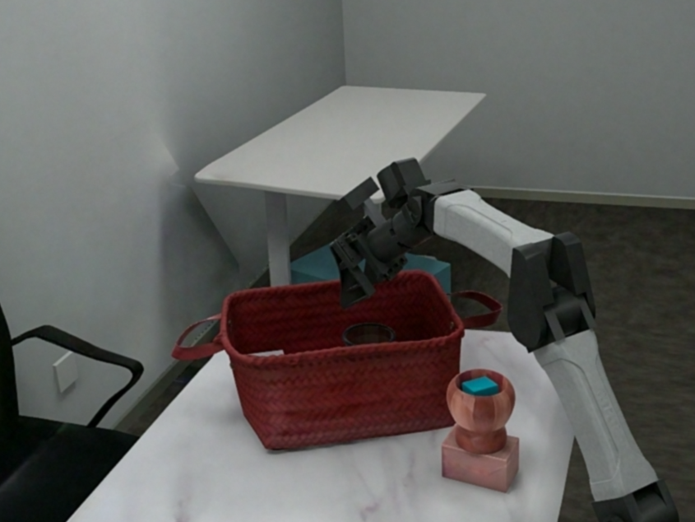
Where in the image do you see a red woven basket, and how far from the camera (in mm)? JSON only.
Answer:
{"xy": [410, 379], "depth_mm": 1463}

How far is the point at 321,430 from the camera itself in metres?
1.466

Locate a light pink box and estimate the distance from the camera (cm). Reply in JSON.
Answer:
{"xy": [486, 468], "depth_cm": 135.3}

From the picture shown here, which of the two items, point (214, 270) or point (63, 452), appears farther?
point (214, 270)

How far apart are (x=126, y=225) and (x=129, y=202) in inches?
2.75

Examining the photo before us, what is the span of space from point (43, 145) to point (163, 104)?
0.632 m

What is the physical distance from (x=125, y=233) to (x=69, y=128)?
0.419 meters

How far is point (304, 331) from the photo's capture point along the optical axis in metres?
1.663

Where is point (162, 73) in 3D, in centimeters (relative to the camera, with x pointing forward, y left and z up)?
(290.6, 57.7, 58.3)

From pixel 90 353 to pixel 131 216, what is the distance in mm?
852

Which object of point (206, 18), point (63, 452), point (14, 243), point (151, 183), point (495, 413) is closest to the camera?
point (495, 413)

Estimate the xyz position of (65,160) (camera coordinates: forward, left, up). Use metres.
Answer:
(2.455, 0.745, 0.266)

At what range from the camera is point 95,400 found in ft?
8.831

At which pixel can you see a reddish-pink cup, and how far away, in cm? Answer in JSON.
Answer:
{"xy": [474, 417], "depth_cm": 131.1}

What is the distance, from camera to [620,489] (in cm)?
110.7

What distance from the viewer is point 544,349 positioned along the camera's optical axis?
3.805 feet

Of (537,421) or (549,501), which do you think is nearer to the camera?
(549,501)

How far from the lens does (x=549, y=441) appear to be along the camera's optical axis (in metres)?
1.480

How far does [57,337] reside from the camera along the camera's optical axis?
2.039 m

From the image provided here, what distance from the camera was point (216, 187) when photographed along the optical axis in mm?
3341
